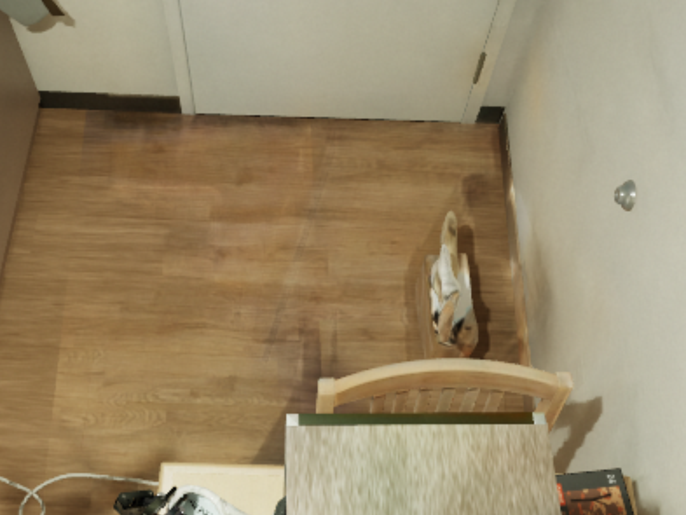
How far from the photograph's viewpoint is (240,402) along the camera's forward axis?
2.39 m

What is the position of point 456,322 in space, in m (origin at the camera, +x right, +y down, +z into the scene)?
(0.311, 0.178, 2.331)

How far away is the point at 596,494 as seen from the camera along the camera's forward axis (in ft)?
5.00

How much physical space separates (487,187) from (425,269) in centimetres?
52.4

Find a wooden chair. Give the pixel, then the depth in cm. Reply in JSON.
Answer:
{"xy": [332, 395], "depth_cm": 153.2}

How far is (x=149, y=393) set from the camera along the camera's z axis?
238.4cm

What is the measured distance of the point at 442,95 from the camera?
9.099ft

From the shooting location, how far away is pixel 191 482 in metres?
1.53

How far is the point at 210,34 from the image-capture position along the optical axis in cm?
251.4

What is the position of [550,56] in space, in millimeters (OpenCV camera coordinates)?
(573, -556, 2362)

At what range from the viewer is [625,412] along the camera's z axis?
1.72m

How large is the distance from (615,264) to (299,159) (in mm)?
1267

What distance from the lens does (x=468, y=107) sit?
283.1 centimetres

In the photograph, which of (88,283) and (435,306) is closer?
(435,306)

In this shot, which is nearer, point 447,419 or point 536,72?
point 447,419

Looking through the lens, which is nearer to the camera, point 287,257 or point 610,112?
point 610,112

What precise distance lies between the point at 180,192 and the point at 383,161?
0.68 meters

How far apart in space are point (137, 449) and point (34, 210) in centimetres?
86.9
